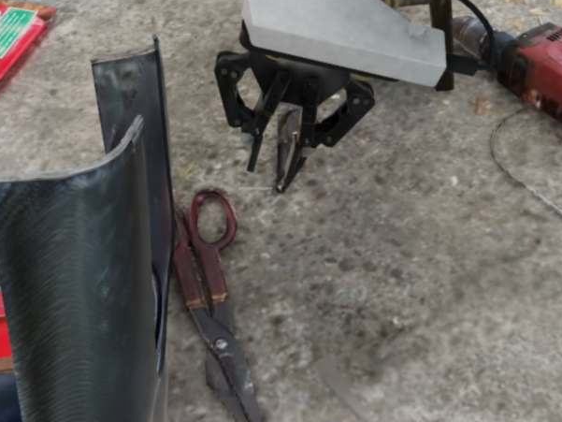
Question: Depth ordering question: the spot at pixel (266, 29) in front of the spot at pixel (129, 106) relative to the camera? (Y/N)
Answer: Y

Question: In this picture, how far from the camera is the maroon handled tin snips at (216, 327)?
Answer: 64.8 cm.

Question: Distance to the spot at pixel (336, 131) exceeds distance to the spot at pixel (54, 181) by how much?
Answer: Just about 30.8 cm.

